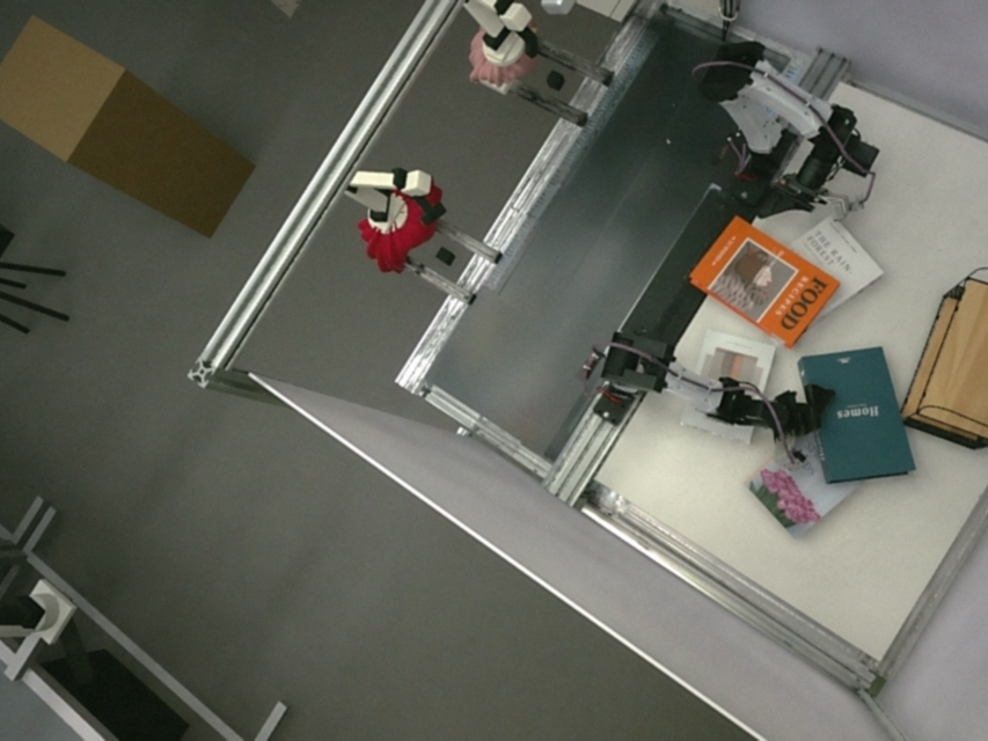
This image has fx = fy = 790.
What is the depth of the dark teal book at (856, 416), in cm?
167.6
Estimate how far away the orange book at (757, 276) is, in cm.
173.3
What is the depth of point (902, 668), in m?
1.643
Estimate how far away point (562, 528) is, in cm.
141.3
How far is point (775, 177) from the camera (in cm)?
187.1
